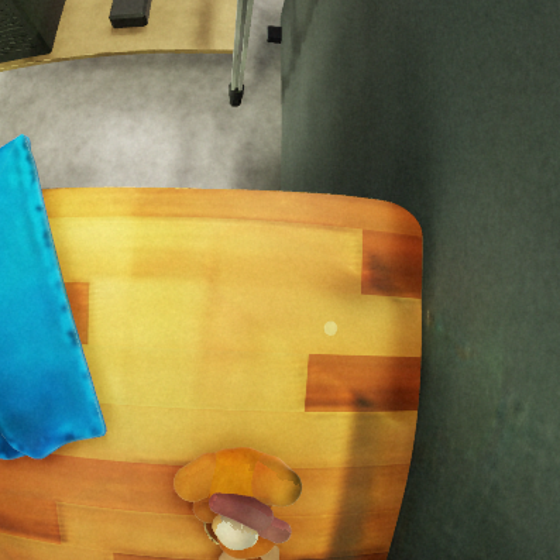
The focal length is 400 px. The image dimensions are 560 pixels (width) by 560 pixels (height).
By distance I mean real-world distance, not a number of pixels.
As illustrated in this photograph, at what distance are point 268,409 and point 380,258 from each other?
3.64 inches

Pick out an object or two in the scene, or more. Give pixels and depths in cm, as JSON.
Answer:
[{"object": "plush toy", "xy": [250, 531], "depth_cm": 14.4}]

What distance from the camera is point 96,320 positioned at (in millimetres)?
172

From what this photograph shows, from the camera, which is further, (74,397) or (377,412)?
(377,412)

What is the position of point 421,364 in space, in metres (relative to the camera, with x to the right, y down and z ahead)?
(0.075, 0.042, 0.197)

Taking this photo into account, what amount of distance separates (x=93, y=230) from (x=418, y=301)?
0.542 feet

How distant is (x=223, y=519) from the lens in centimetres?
14.5

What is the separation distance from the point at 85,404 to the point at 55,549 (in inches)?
3.95

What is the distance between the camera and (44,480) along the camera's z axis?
16.1 centimetres

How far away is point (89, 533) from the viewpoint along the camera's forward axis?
0.535 feet

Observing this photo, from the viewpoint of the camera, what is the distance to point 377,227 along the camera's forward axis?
196 millimetres

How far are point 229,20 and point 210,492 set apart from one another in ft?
2.21

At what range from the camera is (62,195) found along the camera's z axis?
0.17m

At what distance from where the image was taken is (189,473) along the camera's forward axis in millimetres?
152

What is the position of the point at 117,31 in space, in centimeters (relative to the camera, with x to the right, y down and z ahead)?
(-24.7, -42.5, 53.5)

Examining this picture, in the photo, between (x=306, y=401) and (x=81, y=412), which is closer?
(x=81, y=412)

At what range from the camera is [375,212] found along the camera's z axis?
0.645ft
